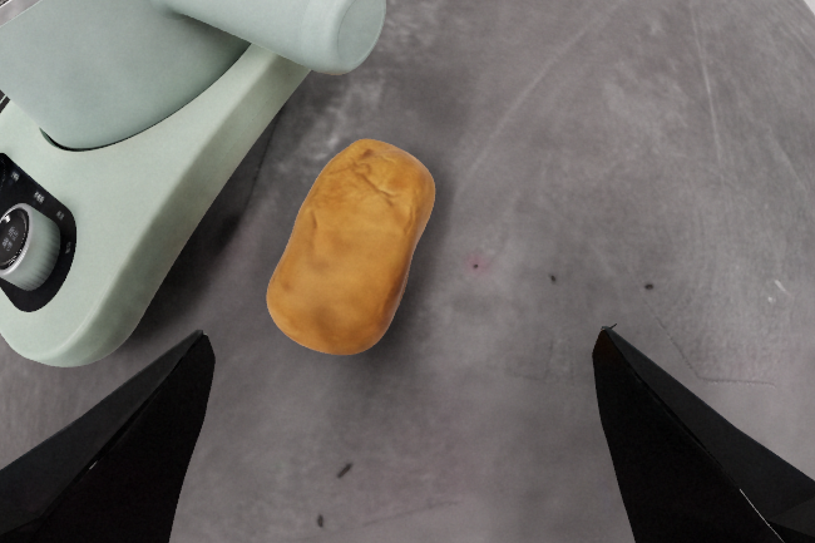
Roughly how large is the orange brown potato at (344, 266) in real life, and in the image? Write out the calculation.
Actual size ~ 8.5 cm
Edge pixels: (311, 348), (395, 146)
Apparent size = sqrt((395 - 311)**2 + (348 - 146)**2) = 219 px
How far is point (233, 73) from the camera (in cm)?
16.9
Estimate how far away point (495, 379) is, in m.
0.17
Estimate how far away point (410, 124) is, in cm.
22.3
